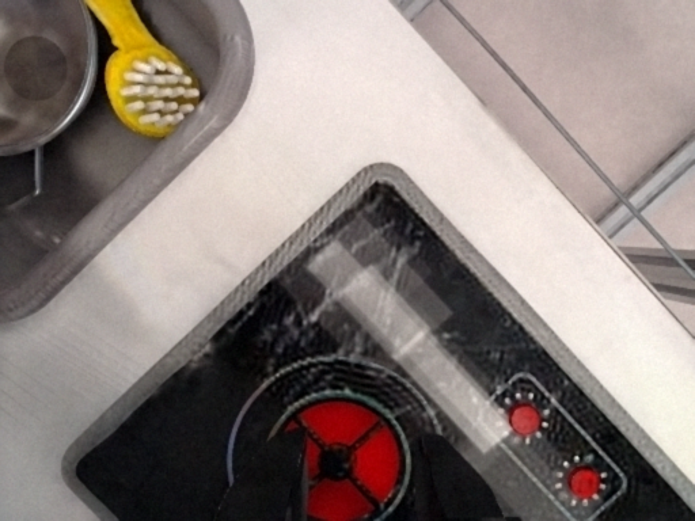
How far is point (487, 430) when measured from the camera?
0.186 m

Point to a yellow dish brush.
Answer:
[158, 95]

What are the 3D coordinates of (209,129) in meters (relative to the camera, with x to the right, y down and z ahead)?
(-0.054, -0.051, 0.177)

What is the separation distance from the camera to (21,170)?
0.239m

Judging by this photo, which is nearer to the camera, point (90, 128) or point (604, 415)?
point (604, 415)

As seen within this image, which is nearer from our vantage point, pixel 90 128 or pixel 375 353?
pixel 375 353

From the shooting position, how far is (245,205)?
7.28 inches

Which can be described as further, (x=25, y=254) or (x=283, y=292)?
(x=25, y=254)

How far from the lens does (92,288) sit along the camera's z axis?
0.187 meters

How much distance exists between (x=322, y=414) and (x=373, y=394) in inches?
0.90

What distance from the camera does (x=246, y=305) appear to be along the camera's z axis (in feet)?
0.602

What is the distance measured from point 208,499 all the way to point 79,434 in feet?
0.202

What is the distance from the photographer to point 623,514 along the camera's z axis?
0.616 ft

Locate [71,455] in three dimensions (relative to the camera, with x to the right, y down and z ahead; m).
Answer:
(-0.115, 0.081, 0.188)

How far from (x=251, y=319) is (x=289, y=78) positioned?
99 millimetres

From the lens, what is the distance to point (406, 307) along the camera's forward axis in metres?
0.183

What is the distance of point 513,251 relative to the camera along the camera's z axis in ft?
0.608

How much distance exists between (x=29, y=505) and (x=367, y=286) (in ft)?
0.569
